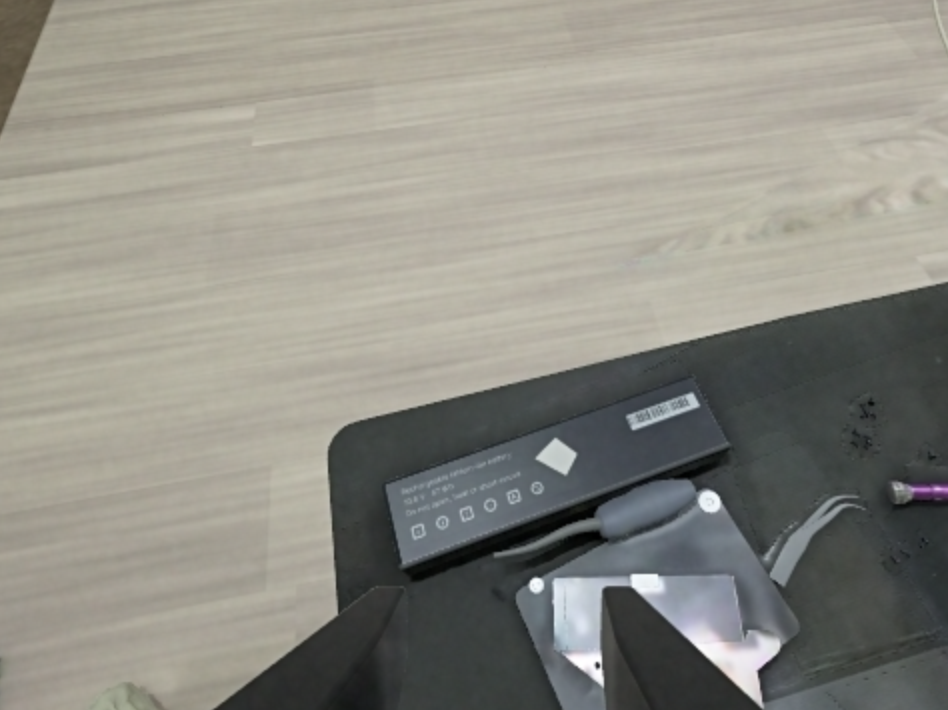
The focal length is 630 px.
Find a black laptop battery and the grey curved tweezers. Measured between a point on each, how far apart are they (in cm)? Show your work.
Black laptop battery: at (603, 447), depth ≈ 38.1 cm
Grey curved tweezers: at (811, 527), depth ≈ 36.9 cm
Gap across the image ≈ 12.8 cm
Depth gap = 38.1 - 36.9 = 1.2 cm
Total distance = √(gap across the image² + depth gap²) = √(12.8² + 1.2²) = 12.9 cm
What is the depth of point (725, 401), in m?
0.418
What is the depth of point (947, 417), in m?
0.407
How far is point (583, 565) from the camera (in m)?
0.361
